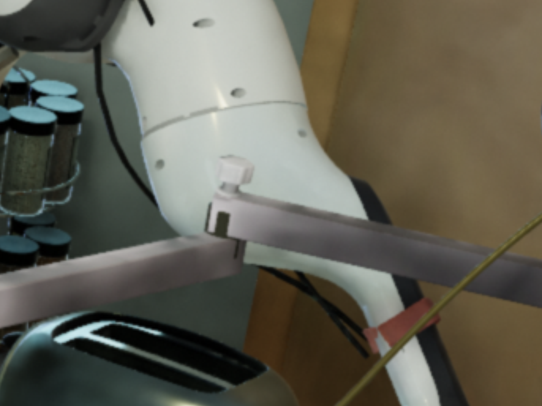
From this vantage point, how far off is point (179,392)?
A) 1.9ft
B) 7.2ft
C) 1.0ft
D) 3.7ft
B
Pick the farther one: point (468,179) or point (185,56).
A) point (468,179)
B) point (185,56)
A
Looking from the camera, how much further away is point (539,37) than point (57,269)?
A) 5.3ft
B) 2.4ft
B
Estimate how far from the lens point (150,351) is.
A) 5.1ft
B) 11.5ft
C) 7.6ft
D) 3.4ft
C
Find the depth of point (414,103).
A) 8.1ft
B) 3.8ft
A
